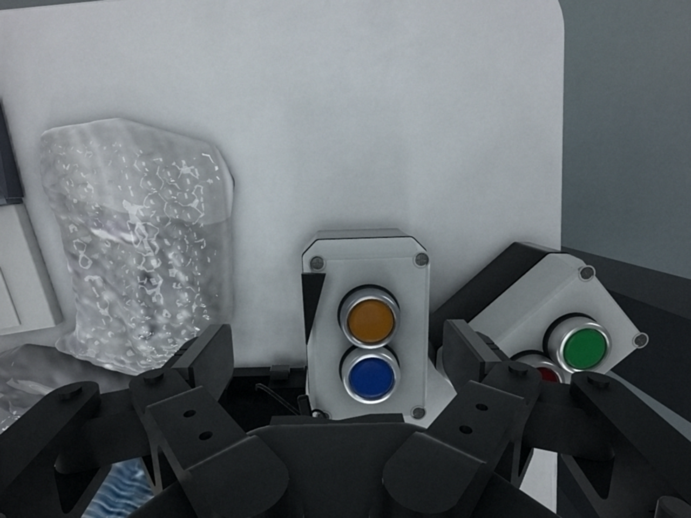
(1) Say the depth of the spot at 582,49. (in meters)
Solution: Looks like 0.897 m.
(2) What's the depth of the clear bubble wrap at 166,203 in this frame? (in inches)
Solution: Somewhere near 8.4 in.
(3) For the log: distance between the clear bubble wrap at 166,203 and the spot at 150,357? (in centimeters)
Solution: They're about 10.0 cm apart.
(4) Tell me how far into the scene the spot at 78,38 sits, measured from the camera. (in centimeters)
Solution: Estimated at 21.0 cm.
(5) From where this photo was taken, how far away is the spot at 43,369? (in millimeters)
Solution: 234 mm, roughly.
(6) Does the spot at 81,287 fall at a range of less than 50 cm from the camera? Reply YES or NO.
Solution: YES.
